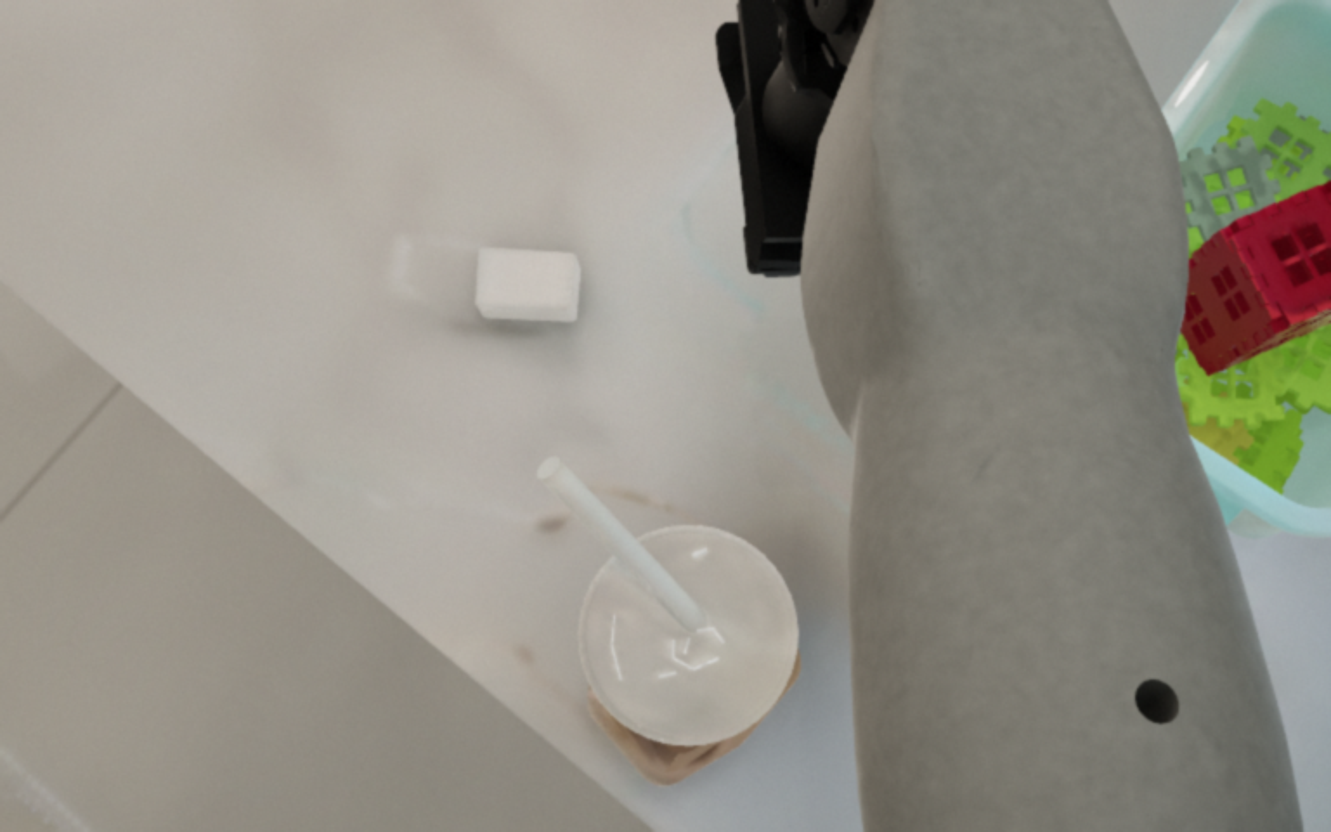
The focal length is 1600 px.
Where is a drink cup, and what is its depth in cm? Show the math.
Pixel: (744, 663)
Endpoints: (606, 695), (770, 575)
Span in pixels = √((770 − 606)² + (695 − 575)²) = 203 px
Real span ≈ 8.8 cm
Distance = focal length × real span ÷ span in pixels = 1600 × 8.8 ÷ 203 = 69.4 cm
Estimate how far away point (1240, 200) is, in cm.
82.0
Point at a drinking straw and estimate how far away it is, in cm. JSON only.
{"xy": [669, 595], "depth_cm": 68.2}
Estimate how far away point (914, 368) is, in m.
0.420
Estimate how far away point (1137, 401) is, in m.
0.408
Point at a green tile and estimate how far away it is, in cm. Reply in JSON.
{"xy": [1292, 378], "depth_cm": 80.2}
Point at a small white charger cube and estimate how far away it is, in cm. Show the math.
Pixel: (505, 279)
Endpoints: (476, 282), (578, 288)
Span in pixels = √((578 − 476)² + (288 − 282)²) = 102 px
Real span ≈ 5.5 cm
Distance = focal length × real span ÷ span in pixels = 1600 × 5.5 ÷ 102 = 86.3 cm
